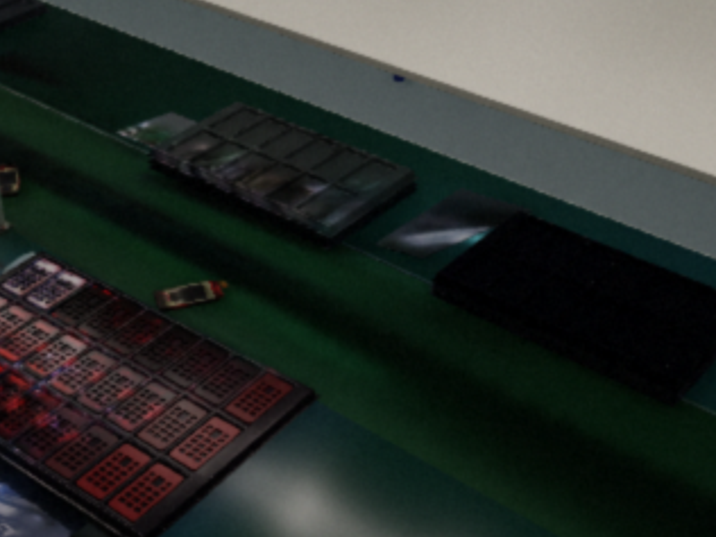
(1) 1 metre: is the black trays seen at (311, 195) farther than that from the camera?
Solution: Yes.
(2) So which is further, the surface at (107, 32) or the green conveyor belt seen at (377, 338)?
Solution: The surface at (107, 32).
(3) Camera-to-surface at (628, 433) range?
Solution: About 1.80 metres.
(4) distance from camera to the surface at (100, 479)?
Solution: About 1.66 metres.
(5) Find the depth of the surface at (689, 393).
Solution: About 1.88 metres.
